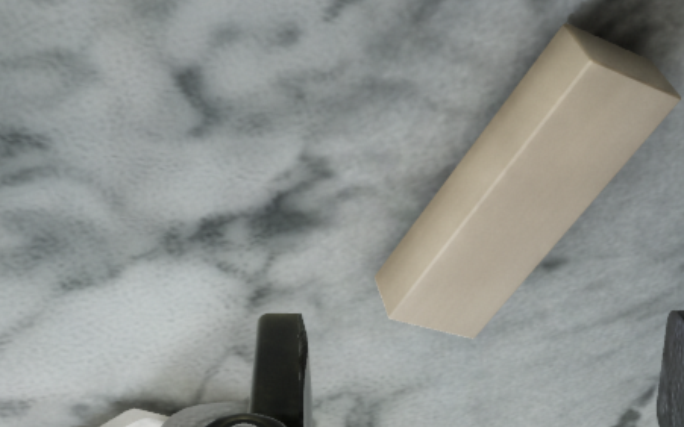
The estimated depth of pixel 530,230 from the camera is 0.219 meters.
The wooden block @ 536,182 lies at roughly 0.209 meters from the camera.
From where the picture was taken, pixel 270,79 is about 0.195 meters away.
Pixel 178,221 is at a depth of 0.214 meters.
